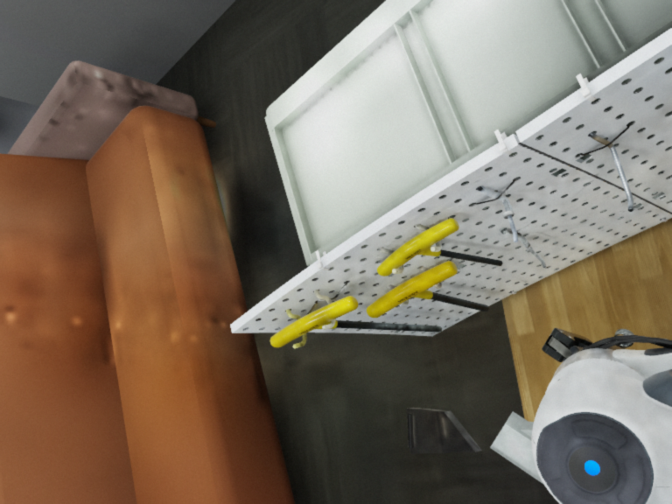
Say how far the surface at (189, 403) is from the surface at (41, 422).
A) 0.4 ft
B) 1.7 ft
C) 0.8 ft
B
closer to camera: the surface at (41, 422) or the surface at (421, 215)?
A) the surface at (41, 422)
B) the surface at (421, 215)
B
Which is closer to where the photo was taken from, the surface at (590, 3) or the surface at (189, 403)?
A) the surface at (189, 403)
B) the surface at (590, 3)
B
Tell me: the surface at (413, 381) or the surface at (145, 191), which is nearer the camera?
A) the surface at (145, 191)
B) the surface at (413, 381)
B
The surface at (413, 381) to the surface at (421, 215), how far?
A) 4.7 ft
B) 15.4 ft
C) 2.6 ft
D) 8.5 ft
A
